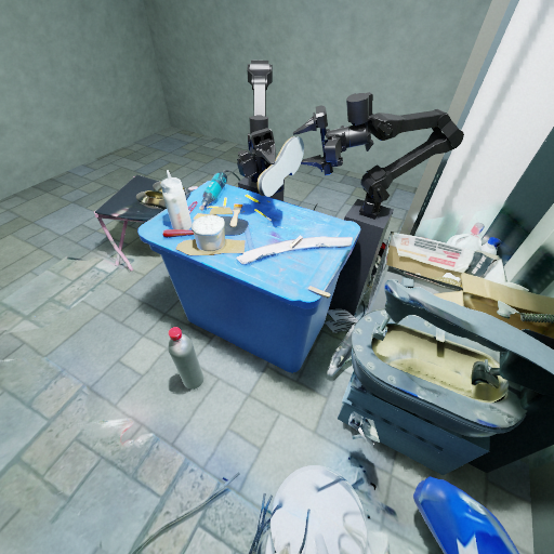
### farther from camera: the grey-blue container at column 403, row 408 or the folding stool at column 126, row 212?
folding stool

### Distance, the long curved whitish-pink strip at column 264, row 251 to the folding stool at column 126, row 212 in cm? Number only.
79.6

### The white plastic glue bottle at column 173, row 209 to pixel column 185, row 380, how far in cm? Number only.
59.5

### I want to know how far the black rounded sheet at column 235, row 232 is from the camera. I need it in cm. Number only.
96.1

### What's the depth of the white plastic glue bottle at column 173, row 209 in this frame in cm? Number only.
89.6

